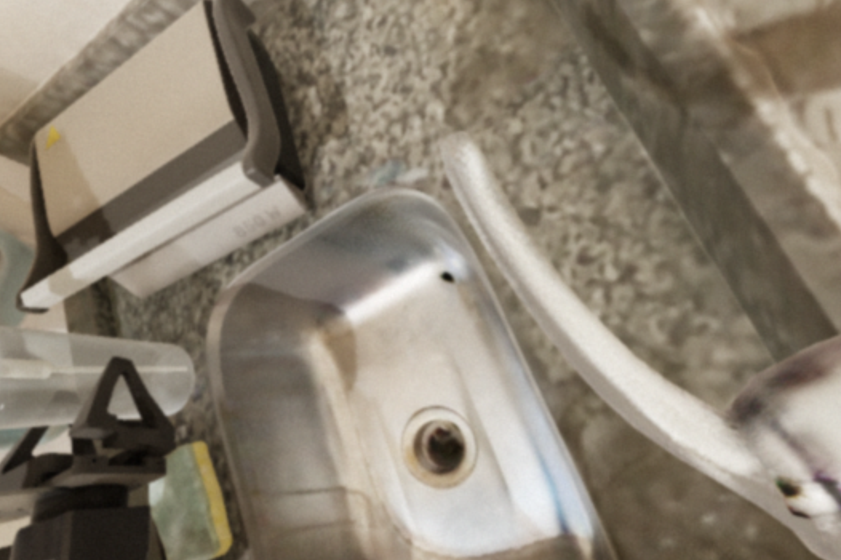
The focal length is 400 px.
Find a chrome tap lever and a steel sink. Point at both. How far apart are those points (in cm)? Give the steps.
Chrome tap lever: pixel (701, 448), depth ≈ 6.4 cm
Steel sink: pixel (429, 506), depth ≈ 47.8 cm
Offset across the image ≈ 18.5 cm
Depth offset = 47.8 - 6.4 = 41.4 cm
Total distance = sqrt(offset across the image^2 + depth offset^2) = sqrt(18.5^2 + 41.4^2) = 45.3 cm
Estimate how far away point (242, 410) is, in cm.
42.4
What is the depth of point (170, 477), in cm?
38.1
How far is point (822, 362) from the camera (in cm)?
5.8
